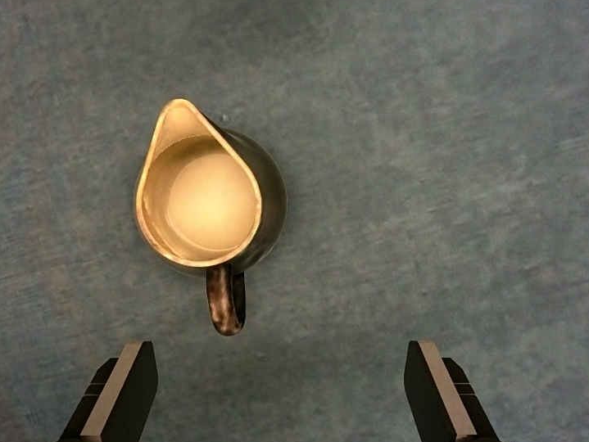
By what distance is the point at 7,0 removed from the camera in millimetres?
262

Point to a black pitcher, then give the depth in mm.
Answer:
(223, 173), 269 mm

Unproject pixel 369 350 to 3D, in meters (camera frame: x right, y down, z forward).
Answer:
(0.050, 0.087, 0.283)

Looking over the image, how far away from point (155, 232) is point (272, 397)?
13.5 cm

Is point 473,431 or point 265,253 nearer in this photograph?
point 473,431

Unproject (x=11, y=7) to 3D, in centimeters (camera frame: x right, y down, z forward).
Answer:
(-18.1, -13.6, 26.2)

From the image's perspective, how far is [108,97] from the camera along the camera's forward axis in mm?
268

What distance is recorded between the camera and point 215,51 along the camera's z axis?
26.8 cm

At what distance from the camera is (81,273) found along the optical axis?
274mm

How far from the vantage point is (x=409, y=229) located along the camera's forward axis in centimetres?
27.9

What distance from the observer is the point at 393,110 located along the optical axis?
0.899 ft

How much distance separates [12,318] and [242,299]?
16.5 cm

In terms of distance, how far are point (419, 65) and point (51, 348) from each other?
0.306 metres

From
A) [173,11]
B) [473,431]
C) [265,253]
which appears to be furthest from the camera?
[173,11]

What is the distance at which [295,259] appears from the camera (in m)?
0.278

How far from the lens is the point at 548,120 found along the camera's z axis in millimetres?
278

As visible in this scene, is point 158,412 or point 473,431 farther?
point 158,412

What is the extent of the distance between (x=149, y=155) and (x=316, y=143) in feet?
0.371
